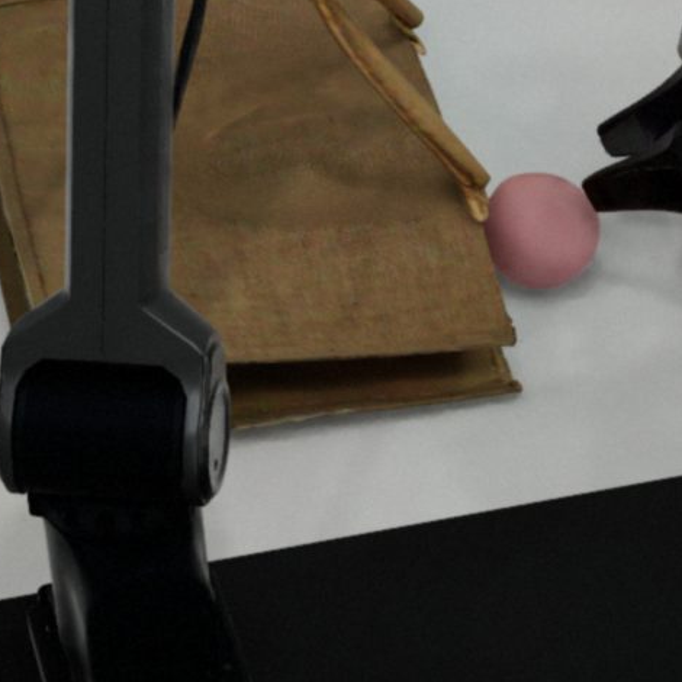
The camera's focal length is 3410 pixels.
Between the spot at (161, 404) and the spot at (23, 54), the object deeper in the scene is the spot at (23, 54).
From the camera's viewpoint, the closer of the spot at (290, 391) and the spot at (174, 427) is the spot at (174, 427).
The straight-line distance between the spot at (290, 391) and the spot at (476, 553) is 0.24 m.
